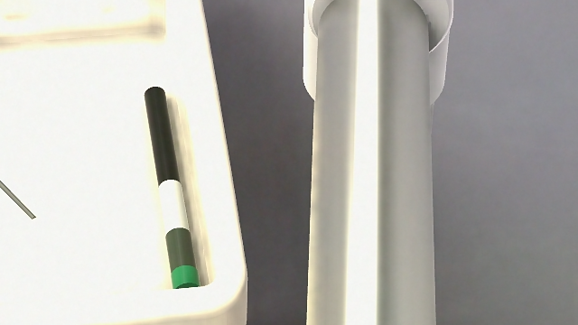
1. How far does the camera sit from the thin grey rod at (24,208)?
The thin grey rod at (24,208) appears at a camera distance of 747 millimeters.
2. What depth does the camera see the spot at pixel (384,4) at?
The distance from the camera to the spot at pixel (384,4) comes out to 328 millimeters.
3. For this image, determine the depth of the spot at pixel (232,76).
Seen from the camera, the spot at pixel (232,76) lies at a depth of 905 millimeters.
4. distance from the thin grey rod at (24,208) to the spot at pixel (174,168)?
A straight line from the thin grey rod at (24,208) to the spot at pixel (174,168) would be 61 millimeters long.
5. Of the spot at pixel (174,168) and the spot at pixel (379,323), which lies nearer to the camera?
Looking at the spot at pixel (174,168) and the spot at pixel (379,323), what sits nearer the lens is the spot at pixel (379,323).
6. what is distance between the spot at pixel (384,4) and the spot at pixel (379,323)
A string stretched from the spot at pixel (384,4) to the spot at pixel (379,323) would measure 72 millimeters.
